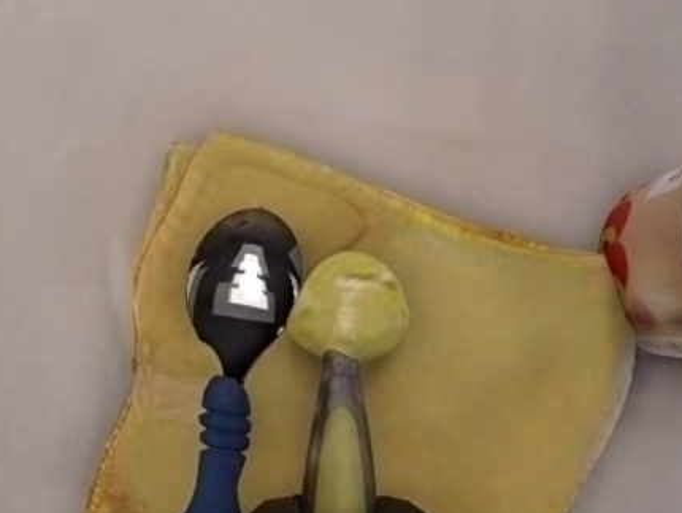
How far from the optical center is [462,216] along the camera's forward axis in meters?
0.178

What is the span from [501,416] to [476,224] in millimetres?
60

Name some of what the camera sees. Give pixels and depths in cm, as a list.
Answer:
- blue-handled spoon (240, 324): 15.0 cm
- tin can (666, 248): 13.4 cm
- slender utensil (362, 327): 13.4 cm

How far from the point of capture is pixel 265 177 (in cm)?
16.7

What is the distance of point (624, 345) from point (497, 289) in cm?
5.2

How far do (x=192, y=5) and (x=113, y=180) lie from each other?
0.233 ft

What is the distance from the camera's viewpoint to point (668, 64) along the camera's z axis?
0.188 meters

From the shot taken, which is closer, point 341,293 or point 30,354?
point 341,293

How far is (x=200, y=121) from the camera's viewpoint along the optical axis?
7.08 inches

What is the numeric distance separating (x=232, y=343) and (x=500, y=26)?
14.6 centimetres

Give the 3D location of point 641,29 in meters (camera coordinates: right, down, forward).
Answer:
(0.121, -0.095, 0.189)

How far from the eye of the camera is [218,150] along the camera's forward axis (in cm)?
16.5

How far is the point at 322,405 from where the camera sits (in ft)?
0.430

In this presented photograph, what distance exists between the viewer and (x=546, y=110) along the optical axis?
0.183 m

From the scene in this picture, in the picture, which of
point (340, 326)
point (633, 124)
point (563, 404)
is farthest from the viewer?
point (633, 124)

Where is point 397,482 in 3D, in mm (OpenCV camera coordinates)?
(18, 69, 158)

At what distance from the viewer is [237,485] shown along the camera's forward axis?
151 mm

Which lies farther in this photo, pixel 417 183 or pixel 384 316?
pixel 417 183
